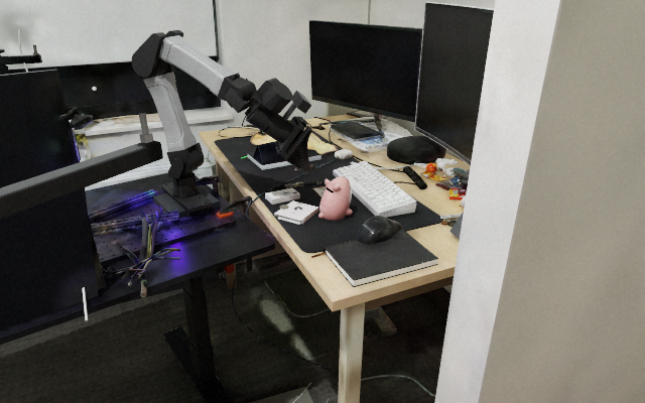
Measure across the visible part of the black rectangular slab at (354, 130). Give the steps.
Physical span: about 15.2 cm
Edge pixels: (335, 130), (375, 130)
Span in the image = 375 - 335 = 40 px
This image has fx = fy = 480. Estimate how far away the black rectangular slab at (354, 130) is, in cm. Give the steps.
Distance = focal length * physical span / span in the image = 480 * 15.2 / 40 = 182.4 cm
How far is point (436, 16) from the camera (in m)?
1.459
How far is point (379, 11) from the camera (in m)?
2.145
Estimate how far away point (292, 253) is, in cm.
111.7
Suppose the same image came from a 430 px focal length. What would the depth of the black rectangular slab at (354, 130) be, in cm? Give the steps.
Distance = focal length * physical span / span in the image = 430 * 15.2 / 40 = 163.4 cm
